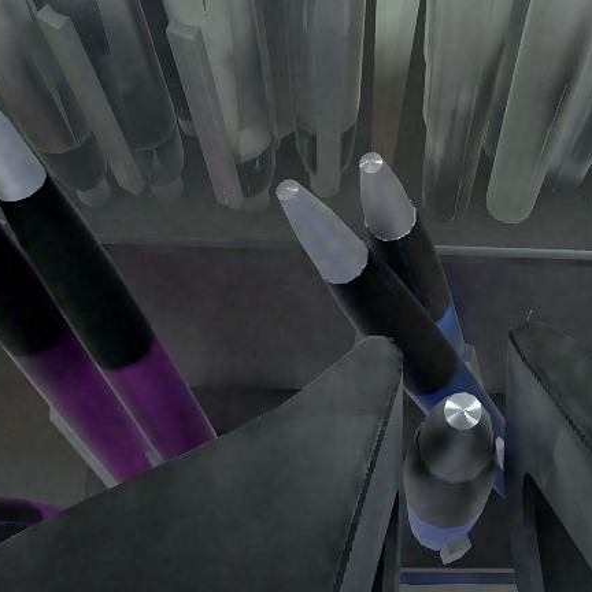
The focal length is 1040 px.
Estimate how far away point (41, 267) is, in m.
0.149
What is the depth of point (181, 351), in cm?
23.4
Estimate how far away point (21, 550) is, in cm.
4.7
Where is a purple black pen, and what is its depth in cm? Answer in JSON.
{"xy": [165, 393], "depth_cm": 17.8}
